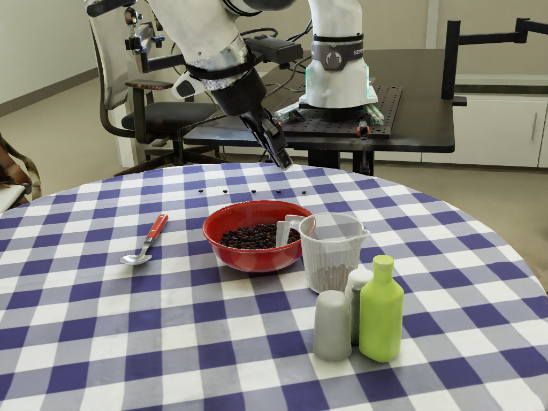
Q1. I want to know how far the clear container at [335, 246] is from the camera.
A1. 0.697 metres

Q2. Which one's further back, the red bowl at [228, 256] or the grey shaker at [331, 348]?
A2. The red bowl

Q3. does the camera sit more than 1.1 metres from the green bottle at [377, 292]
Write 1 for yes and 0 for no.
A3. 0

Q4. Measure how far the red bowl at [228, 256] and the grey shaker at [331, 348] are from each other.
A4. 0.214 metres

Q5. Is the spoon at [153, 236] nearer than 0.4 metres to the camera or not? Write 1 for yes and 0 for no.
A5. 0

Q6. Say how far the clear container at [335, 246] is from the green bottle at [377, 292].
A6. 0.123 metres

